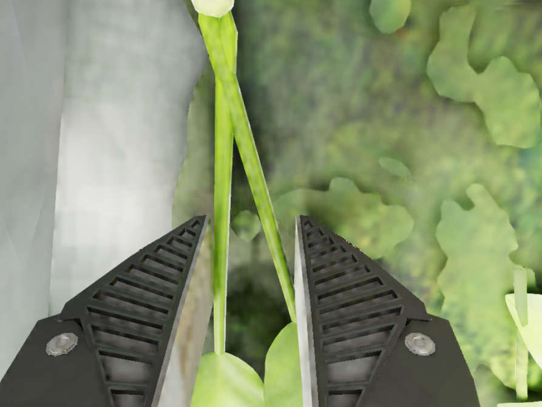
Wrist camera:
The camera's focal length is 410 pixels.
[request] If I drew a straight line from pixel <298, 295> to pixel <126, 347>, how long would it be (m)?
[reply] approx. 0.05 m
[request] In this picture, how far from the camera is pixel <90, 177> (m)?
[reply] approx. 0.14 m
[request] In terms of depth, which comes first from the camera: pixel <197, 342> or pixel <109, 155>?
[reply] pixel <197, 342>
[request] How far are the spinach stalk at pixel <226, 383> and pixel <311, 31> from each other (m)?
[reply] approx. 0.12 m
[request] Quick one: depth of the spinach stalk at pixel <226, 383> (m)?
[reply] approx. 0.14 m
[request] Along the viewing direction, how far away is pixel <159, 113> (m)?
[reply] approx. 0.14 m
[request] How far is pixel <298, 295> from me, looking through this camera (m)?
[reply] approx. 0.11 m
